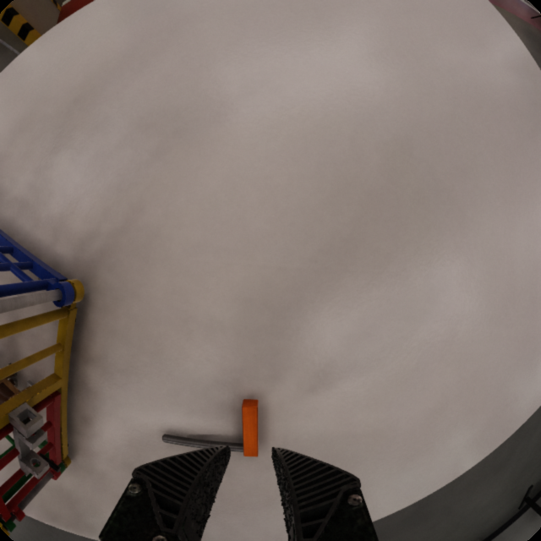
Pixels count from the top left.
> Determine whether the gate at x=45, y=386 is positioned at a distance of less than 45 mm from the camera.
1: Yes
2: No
2
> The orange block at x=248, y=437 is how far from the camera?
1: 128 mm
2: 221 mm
1
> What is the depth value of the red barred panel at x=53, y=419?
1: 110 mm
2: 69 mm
1
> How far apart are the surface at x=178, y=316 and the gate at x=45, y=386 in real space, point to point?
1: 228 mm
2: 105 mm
2
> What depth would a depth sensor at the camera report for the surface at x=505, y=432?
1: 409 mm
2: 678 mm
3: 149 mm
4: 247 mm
3
